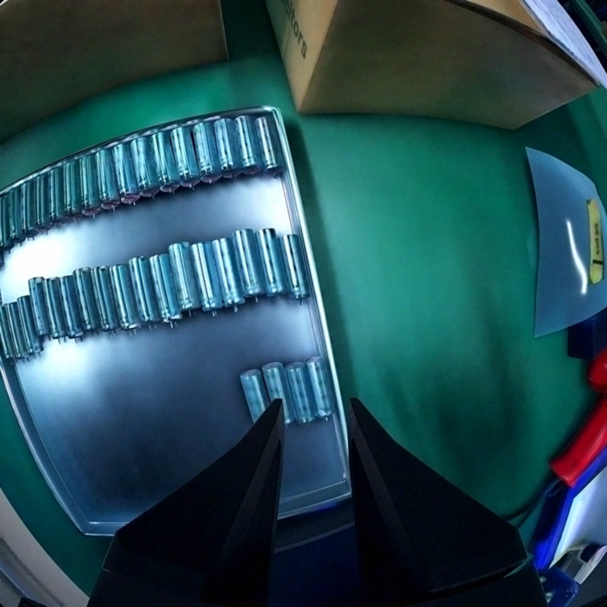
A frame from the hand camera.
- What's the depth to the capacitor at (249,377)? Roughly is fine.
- Depth: 17 cm.
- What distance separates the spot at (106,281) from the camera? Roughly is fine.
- Depth: 15 cm.
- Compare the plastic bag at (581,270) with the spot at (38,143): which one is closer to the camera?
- The spot at (38,143) sits closer.
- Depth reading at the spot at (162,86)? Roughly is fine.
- I'd say 16 cm.
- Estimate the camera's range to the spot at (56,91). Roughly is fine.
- The camera is 12 cm from the spot at (56,91).
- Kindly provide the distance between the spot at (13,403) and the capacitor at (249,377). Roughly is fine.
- Approximately 19 cm.
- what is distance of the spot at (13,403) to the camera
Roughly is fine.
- The depth is 13 cm.
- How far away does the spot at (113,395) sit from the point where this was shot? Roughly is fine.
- Close to 17 cm.
